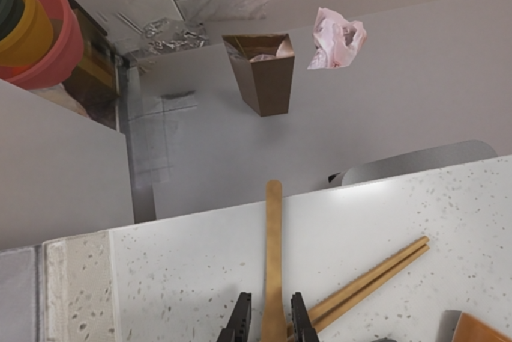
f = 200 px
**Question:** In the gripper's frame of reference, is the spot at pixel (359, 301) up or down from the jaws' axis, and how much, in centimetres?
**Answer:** down: 1.2 cm

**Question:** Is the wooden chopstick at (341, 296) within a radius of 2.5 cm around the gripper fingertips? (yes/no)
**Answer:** no

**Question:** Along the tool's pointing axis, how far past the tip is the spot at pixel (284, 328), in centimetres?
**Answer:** ~1.7 cm

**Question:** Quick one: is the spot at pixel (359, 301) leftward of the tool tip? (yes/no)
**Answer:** no

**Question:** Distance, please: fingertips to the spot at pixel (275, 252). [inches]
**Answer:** ~1.4 in

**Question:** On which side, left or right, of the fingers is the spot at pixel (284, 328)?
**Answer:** right

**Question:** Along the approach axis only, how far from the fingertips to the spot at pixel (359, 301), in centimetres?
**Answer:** ~2.3 cm

